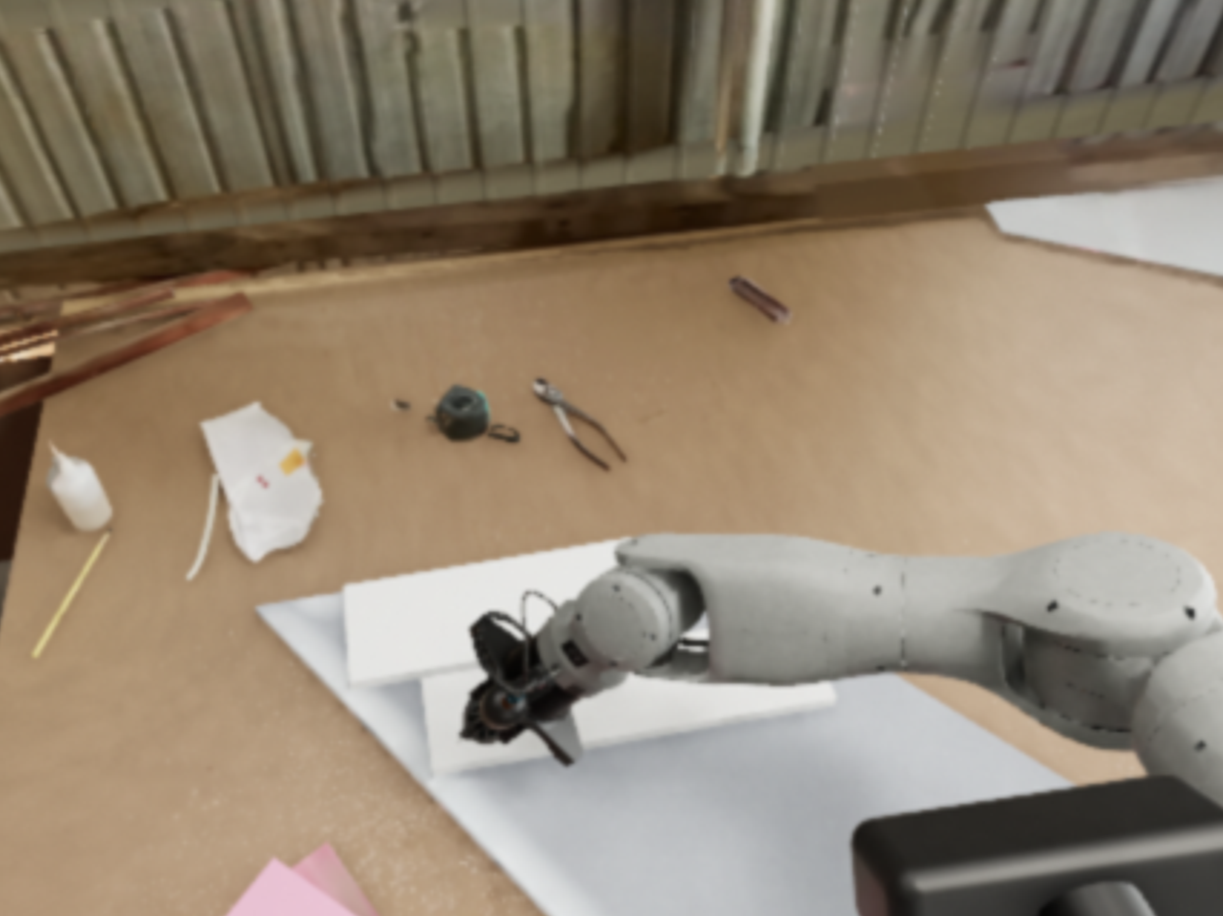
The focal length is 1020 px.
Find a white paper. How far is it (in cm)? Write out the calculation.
Location: (265, 486)
Opposite edges: (224, 490), (312, 465)
Size in the image = √((312 − 224)² + (490 − 465)²) = 91 px
Real size ≈ 11.6 cm
Distance from the camera = focal length × real size / size in the image = 1020 × 11.6 / 91 = 130.0 cm
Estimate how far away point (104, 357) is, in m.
1.497
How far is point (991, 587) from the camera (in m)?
0.652
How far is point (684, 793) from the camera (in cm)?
97.1
